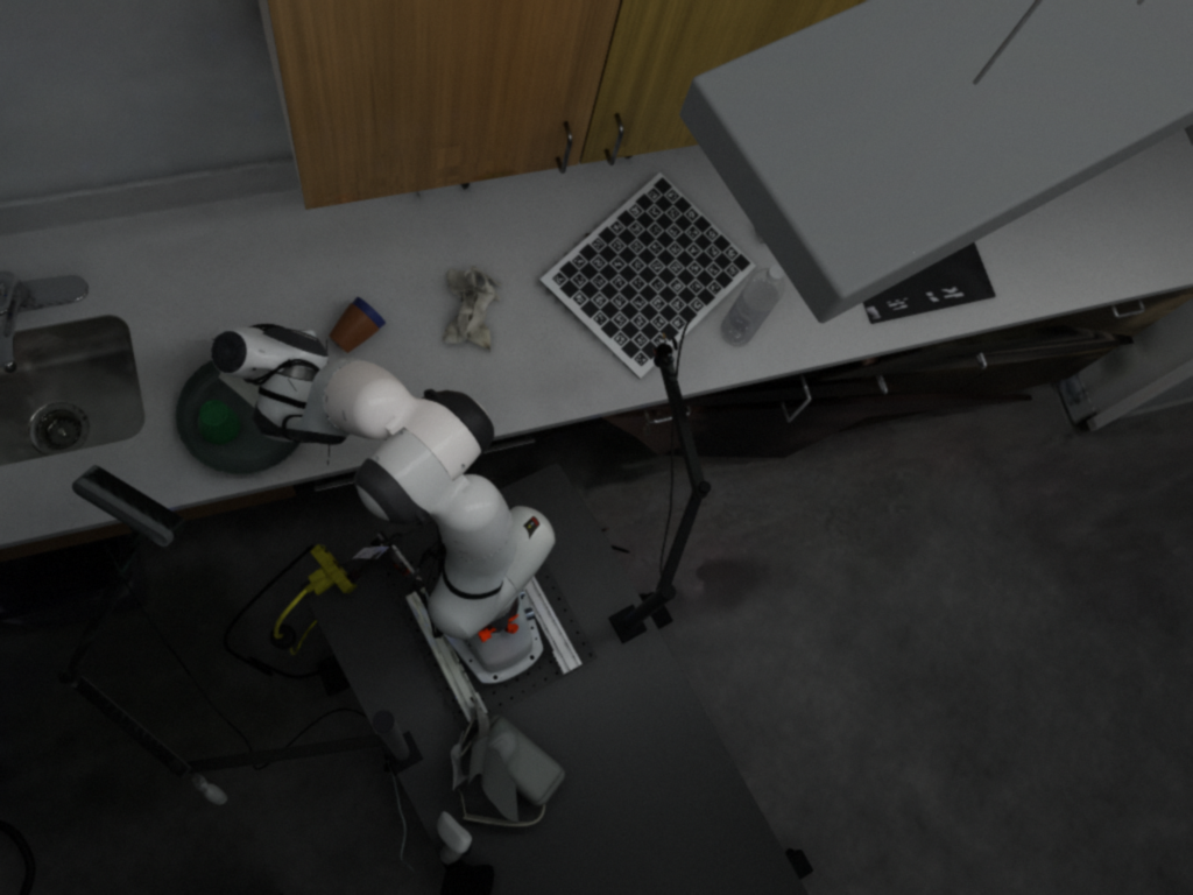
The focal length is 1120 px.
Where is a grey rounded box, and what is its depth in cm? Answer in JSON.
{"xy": [516, 755], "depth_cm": 206.5}
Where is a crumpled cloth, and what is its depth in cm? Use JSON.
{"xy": [473, 330], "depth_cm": 227.7}
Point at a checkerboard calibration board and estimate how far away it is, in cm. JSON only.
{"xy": [619, 273], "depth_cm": 237.4}
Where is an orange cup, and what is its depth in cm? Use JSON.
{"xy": [357, 330], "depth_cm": 220.0}
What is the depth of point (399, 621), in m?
2.183
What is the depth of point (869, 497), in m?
3.270
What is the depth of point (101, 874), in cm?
266.8
